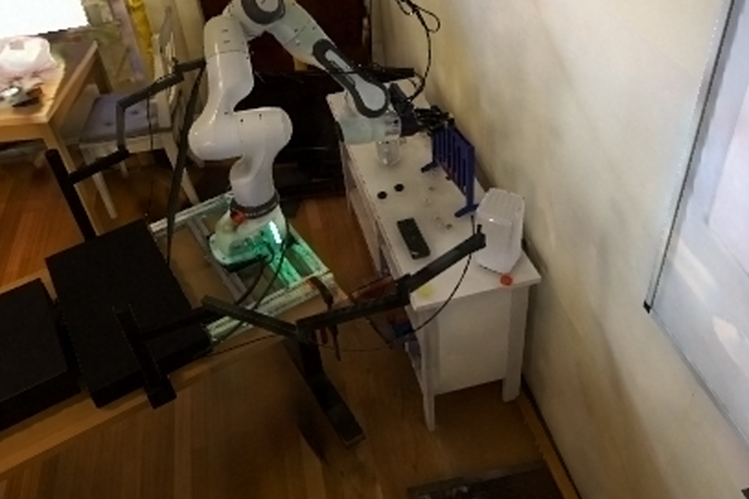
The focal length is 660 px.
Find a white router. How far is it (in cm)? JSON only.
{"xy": [501, 225], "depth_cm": 172.3}
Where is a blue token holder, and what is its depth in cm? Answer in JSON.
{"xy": [448, 142], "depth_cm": 204.9}
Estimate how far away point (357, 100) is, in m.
1.778
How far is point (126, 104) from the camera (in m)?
2.042
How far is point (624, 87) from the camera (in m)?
1.248
